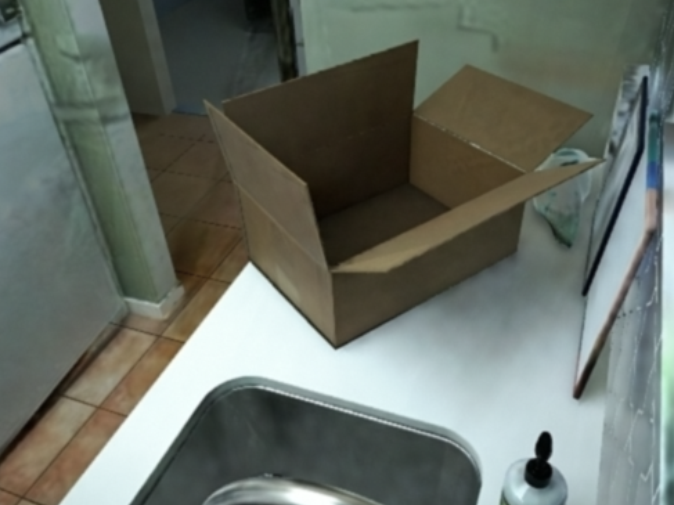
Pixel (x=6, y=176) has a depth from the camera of 1.85 m.
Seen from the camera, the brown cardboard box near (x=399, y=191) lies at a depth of 1.37 m.
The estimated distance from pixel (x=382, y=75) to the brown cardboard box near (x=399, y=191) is 0.27 m.
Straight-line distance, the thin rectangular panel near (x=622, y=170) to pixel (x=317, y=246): 0.50 m.
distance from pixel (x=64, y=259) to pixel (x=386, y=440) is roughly 1.54 m
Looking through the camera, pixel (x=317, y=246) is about 0.91 m away.
